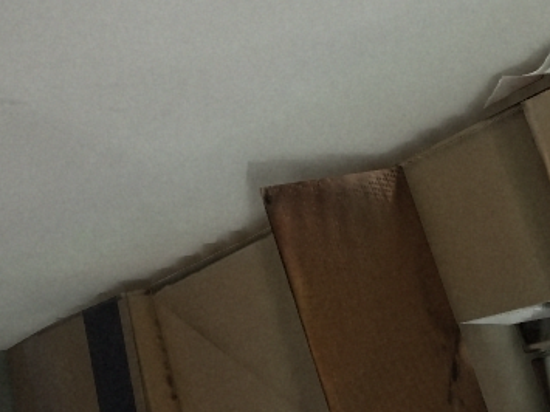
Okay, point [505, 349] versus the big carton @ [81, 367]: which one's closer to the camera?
point [505, 349]
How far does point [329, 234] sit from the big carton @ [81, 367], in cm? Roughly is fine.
79
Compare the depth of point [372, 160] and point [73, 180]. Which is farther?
point [372, 160]
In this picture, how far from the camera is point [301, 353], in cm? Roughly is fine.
79
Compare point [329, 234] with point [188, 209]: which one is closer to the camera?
point [329, 234]
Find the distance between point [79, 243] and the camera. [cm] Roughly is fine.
74
